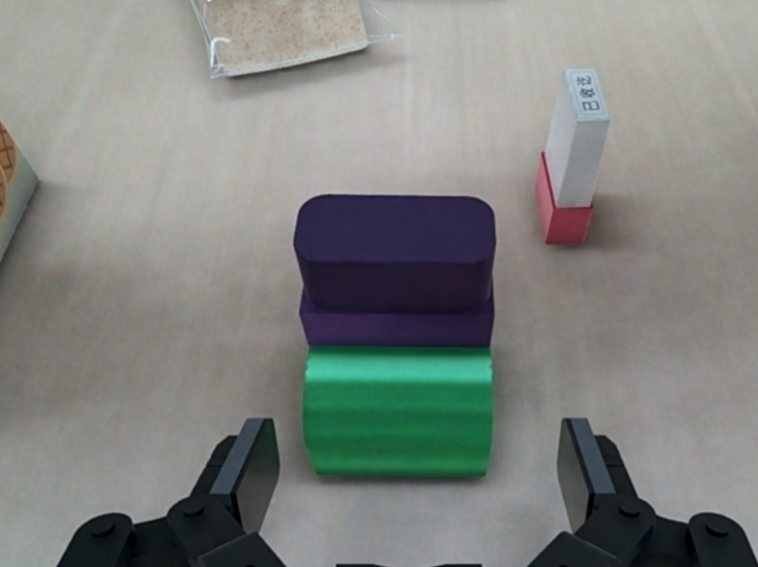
Question: The gripper should point straight at point (16,306). How far must it move in each in-plane direction?
Answer: Left by 0.174 metres / up by 0.007 metres

Question: Please estimate how far the purple toy block located at (353,258) lies ahead of the gripper tips along its pointing axis.
Answer: Around 0.011 metres

Question: What's the approach distance from the fingertips to point (577,326)?
Answer: Around 0.081 metres

Question: Guess how far point (16,306) is from the lens.
Answer: Around 0.268 metres

Question: how far left right up down to get on the purple toy block located at (353,258)
Answer: Left by 0.018 metres / up by 0.052 metres

Question: Give the lateral move that would center the gripper on point (577,326).
Answer: Right by 0.065 metres

